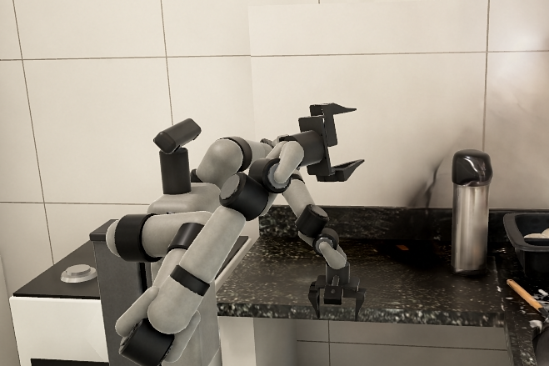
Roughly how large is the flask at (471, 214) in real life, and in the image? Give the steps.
Physical size ~ 36.5 cm
Opposite edges: (471, 274), (472, 148)
Size in the image = sqrt((472 - 471)**2 + (274 - 148)**2) = 126 px
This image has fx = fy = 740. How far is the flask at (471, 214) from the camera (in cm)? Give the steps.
Depth = focal length * physical size / size in the image = 740 * 36.5 / 126 = 214.4 cm
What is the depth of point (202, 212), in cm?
139.8
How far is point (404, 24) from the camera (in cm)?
228.9
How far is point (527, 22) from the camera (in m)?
2.229
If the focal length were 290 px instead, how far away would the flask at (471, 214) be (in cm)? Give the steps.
Depth = focal length * physical size / size in the image = 290 * 36.5 / 126 = 84.0 cm
